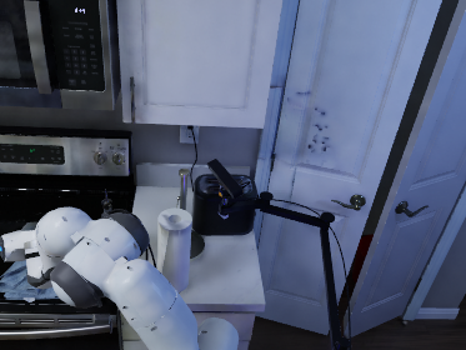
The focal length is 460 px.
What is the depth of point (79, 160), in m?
1.776
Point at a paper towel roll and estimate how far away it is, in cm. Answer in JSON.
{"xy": [173, 255], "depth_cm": 141.3}
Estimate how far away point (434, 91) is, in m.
1.612
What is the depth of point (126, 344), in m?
1.617
